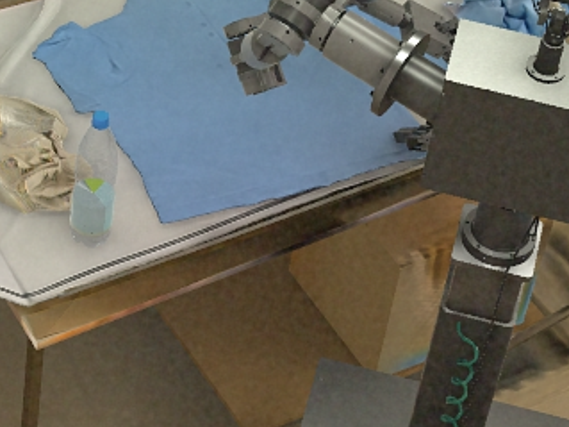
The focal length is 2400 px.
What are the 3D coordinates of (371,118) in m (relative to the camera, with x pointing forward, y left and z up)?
(4.933, -0.179, 0.194)

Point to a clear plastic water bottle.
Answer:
(93, 211)

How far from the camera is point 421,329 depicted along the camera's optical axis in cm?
529.4

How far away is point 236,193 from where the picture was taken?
4.73 metres

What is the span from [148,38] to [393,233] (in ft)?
2.20

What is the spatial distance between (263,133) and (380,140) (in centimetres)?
24.1

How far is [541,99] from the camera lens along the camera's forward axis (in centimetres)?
401.2

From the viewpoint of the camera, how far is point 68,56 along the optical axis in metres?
4.95

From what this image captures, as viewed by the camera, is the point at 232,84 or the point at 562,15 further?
the point at 232,84

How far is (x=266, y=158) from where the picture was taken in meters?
4.82

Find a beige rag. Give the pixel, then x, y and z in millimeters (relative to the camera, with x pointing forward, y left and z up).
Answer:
(27,147), at (4650, 499, 128)

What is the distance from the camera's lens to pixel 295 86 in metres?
4.97

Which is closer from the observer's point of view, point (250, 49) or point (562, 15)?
point (562, 15)

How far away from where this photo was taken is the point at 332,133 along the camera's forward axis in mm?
4889

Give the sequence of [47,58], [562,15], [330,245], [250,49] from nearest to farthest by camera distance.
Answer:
[562,15] → [250,49] → [47,58] → [330,245]

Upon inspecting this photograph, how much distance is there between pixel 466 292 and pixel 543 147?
16.37 inches

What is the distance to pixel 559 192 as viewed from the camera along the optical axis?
4.14 meters

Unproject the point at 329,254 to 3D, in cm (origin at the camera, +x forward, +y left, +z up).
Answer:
(533.7, -9.9, -9.1)

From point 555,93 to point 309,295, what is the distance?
1.56m
